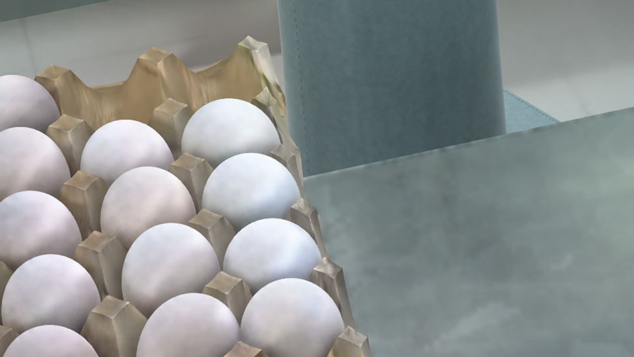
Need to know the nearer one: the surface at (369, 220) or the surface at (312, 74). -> surface at (369, 220)
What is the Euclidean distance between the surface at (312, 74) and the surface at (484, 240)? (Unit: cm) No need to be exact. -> 61
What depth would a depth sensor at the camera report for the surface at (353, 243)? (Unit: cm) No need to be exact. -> 108
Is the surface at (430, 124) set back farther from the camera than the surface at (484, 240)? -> Yes
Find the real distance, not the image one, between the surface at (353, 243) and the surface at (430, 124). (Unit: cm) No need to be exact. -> 60
